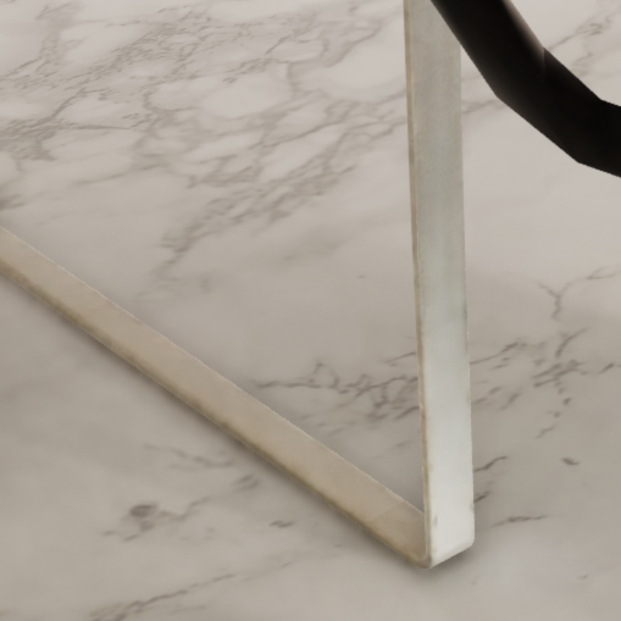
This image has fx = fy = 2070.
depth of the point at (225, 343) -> About 50.5 centimetres
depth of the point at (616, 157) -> About 13.0 centimetres
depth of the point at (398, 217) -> About 55.8 centimetres
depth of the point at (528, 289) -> About 51.9 centimetres
